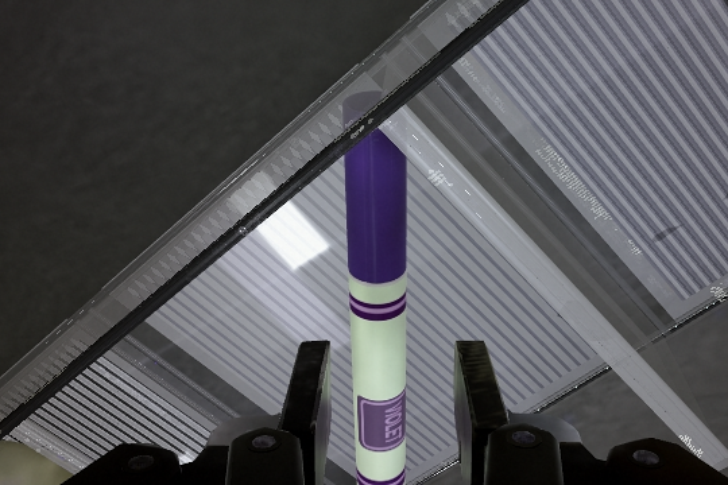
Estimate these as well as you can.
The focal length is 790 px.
Which direction and how far sideways to align the fingertips with pixel (196,121)? Answer in a sentence. Answer: The lateral offset of pixel (196,121) from the gripper fingertips is 0.047 meters left.
Advance the TCP 0.02 meters along its approach direction: would it remain short of pixel (196,121)? Answer: Yep
Estimate the sideways and vertical offset of pixel (316,0) from the gripper's line of sight. Answer in a sentence. Answer: Aligning the claw with pixel (316,0) in the gripper frame takes 0.017 meters left and 0.081 meters up.
Is pixel (26,143) on the gripper's right or left side? Answer in a sentence. Answer: To bring the tool in line with pixel (26,143), nudge it left.
How far past the fingertips, in the pointing direction, is pixel (316,0)? Answer in a sentence. Answer: The gripper's remaining advance to be level with pixel (316,0) is 0.025 meters.
Compute the depth of pixel (26,143) in camera coordinates. Answer in a sentence. Answer: Pixel (26,143) is at a depth of 0.190 meters.
